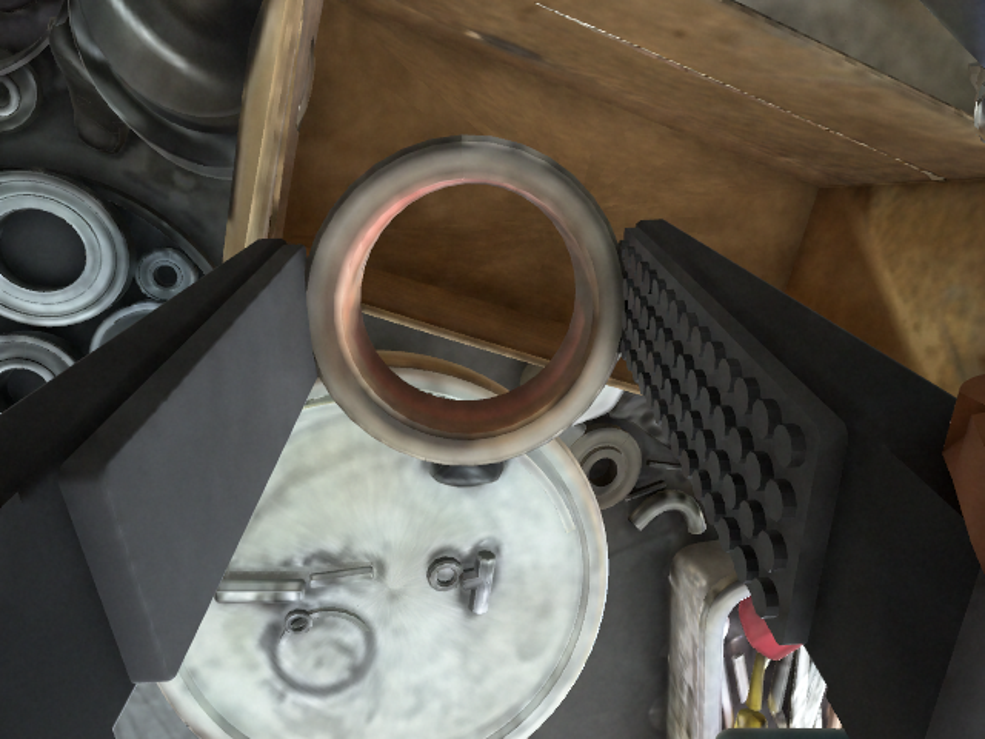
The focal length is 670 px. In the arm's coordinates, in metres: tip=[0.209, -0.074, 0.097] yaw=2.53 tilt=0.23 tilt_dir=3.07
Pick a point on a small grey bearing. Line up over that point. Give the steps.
Small grey bearing: pixel (179, 264)
Going straight down, the gripper lands at: (392, 221)
Gap right in the picture: about -0.071 m
Gap up in the picture: about -0.008 m
Picture right, in the arm's axes = (cos(yaw), sin(yaw)) = (cos(2.53), sin(2.53)) = (-0.819, 0.574)
Picture up, in the arm's axes = (-sin(yaw), cos(yaw)) = (-0.574, -0.819)
Move = gap right * picture right + gap up * picture up = -0.071 * (-0.819, 0.574) + (-0.008) * (-0.574, -0.819) = (0.063, -0.034) m
Target = tip + move = (0.209, -0.074) + (0.063, -0.034) = (0.272, -0.108) m
Distance to move = sqrt(0.063^2 + (-0.034)^2) = 0.072 m
Lined up to begin with (within 0.02 m)? 0.072 >= 0.02, so no
